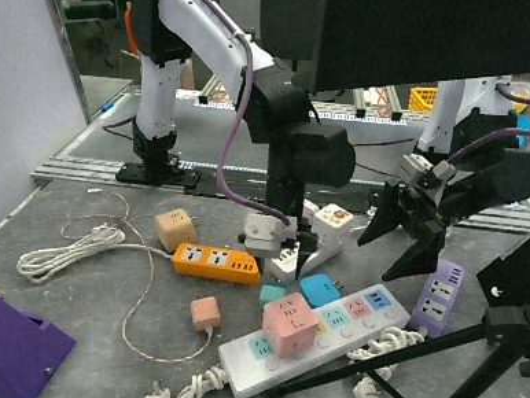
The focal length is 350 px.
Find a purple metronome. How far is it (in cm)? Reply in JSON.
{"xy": [17, 347], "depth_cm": 43.9}
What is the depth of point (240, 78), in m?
0.422
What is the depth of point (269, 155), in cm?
46.6
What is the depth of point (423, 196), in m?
0.495
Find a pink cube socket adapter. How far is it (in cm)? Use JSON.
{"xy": [286, 314], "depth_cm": 48.2}
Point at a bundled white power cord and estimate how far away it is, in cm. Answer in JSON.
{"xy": [111, 239], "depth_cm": 66.8}
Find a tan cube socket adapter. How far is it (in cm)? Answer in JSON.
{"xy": [181, 225], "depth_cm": 65.4}
